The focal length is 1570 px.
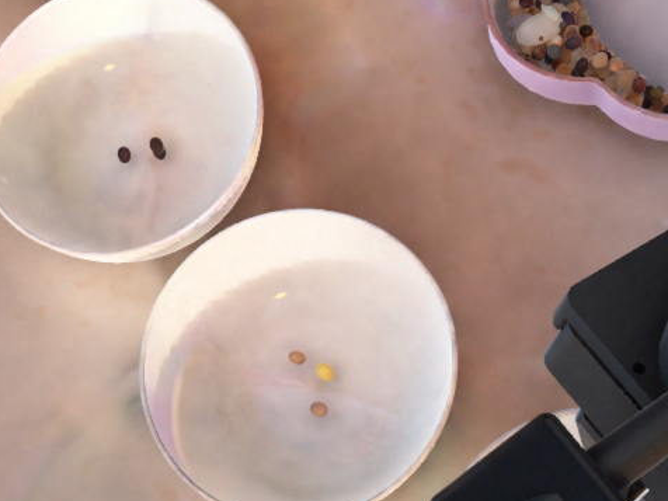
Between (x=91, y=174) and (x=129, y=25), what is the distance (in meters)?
0.07

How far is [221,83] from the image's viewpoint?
66.2 cm

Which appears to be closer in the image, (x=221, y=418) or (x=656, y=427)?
(x=656, y=427)

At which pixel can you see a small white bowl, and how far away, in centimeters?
(119, 59), 67.2 centimeters

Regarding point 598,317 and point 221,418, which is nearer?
point 598,317

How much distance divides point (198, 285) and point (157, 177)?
2.94 inches

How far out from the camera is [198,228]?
1.983 ft

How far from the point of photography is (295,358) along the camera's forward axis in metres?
0.63

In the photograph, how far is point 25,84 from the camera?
2.147ft

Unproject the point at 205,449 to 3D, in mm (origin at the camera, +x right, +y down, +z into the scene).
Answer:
(-50, 77, 608)

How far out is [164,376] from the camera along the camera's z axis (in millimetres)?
602

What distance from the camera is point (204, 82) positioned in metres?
0.67

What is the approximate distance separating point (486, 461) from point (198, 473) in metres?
0.20

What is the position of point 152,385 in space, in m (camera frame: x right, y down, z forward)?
(-0.068, 0.051, 0.590)

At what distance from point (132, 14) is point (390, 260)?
156 millimetres

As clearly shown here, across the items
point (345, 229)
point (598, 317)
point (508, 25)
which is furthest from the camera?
point (508, 25)

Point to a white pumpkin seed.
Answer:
(550, 27)

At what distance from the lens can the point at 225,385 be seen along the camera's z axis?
2.063ft

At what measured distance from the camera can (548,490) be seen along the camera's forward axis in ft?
1.33
